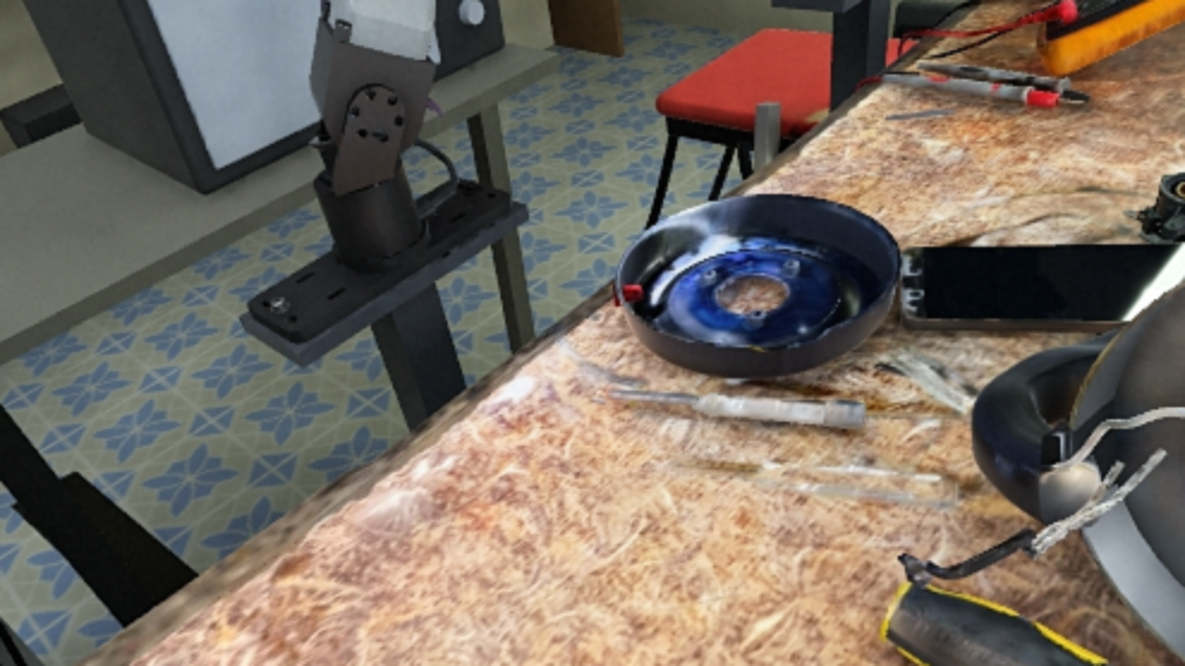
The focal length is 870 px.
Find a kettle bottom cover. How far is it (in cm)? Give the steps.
Position in the image: (819, 327)
Edges: (612, 286), (897, 286)
Span in the image = 897 - 612 = 285 px
True span ≈ 15.0 cm
Depth = focal length · true span / span in the image = 870 · 15.0 / 285 = 45.8 cm
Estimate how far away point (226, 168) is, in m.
1.14
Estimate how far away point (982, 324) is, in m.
0.44
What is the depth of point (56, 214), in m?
1.18
